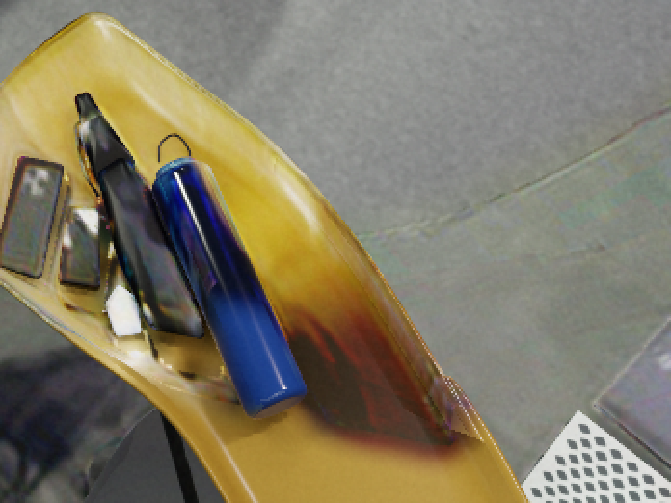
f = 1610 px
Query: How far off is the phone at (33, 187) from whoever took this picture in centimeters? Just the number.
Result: 227
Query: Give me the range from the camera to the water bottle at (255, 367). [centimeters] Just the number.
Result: 214
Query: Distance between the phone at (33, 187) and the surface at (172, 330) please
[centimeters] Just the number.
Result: 29
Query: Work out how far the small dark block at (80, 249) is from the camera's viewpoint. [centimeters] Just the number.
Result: 224
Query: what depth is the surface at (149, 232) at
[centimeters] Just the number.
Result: 223
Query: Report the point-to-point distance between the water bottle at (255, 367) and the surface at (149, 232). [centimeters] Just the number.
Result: 25
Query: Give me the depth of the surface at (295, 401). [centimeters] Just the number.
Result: 218
